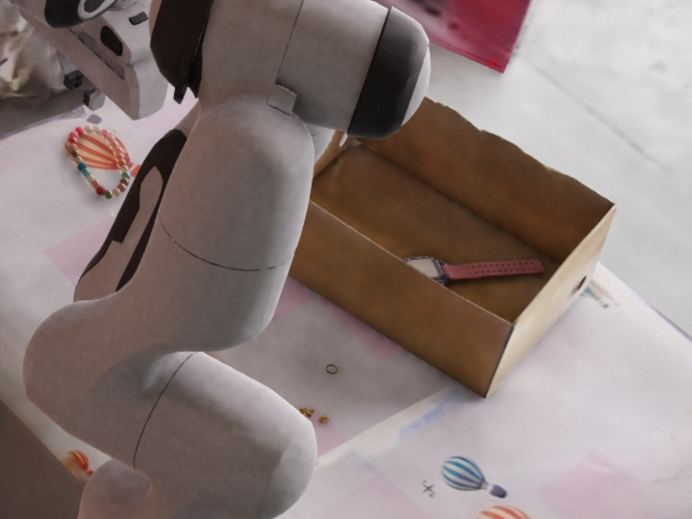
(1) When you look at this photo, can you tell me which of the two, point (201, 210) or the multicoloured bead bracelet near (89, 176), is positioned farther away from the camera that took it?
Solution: the multicoloured bead bracelet near (89, 176)
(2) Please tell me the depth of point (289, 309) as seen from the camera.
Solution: around 2.61 meters
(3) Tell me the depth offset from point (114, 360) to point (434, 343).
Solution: around 0.62 meters
